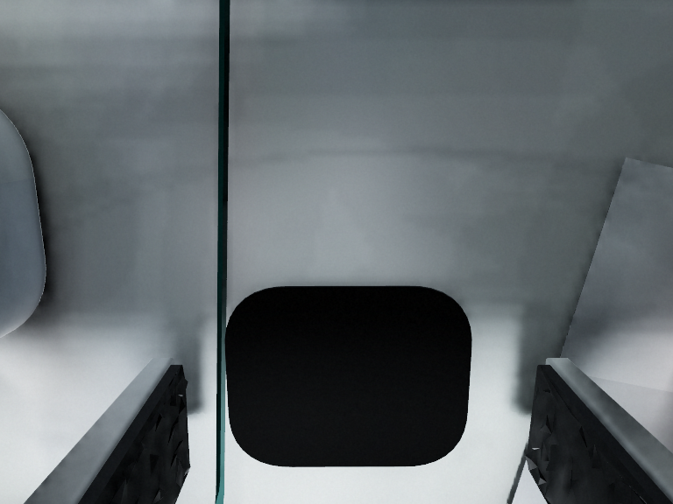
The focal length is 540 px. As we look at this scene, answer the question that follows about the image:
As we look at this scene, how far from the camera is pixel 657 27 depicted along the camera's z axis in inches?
3.95

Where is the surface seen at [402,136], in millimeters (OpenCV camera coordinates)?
(13, -23, 105)

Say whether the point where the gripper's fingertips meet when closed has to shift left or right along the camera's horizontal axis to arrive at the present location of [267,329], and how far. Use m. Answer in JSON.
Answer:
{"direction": "left", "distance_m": 0.019}

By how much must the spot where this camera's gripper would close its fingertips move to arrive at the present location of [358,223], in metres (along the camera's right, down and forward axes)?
(0.000, -0.037, 0.006)

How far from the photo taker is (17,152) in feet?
0.33

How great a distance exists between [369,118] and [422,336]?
0.05 metres

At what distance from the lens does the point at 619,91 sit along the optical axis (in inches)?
4.05

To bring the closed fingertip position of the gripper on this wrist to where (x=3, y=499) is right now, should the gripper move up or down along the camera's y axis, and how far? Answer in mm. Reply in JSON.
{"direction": "down", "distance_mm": 25}

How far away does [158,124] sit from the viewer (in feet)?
0.34

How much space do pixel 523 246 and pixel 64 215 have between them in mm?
93

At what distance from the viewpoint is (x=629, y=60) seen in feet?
0.33

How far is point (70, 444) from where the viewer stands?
0.12 meters

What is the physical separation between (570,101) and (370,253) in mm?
48

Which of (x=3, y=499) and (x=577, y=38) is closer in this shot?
(x=577, y=38)

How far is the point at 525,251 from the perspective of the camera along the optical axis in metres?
0.11

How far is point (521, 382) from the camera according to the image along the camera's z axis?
0.385ft

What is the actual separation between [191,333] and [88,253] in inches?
1.04

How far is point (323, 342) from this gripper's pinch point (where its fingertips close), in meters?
0.02

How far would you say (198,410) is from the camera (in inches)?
4.66

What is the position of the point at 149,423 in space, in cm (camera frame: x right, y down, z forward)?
(-2.8, 2.6, 8.2)

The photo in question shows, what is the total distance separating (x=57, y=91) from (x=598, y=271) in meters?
0.11

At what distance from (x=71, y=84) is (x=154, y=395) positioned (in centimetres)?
6.1

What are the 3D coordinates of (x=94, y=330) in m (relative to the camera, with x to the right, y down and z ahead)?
(-0.051, 0.017, 0.114)
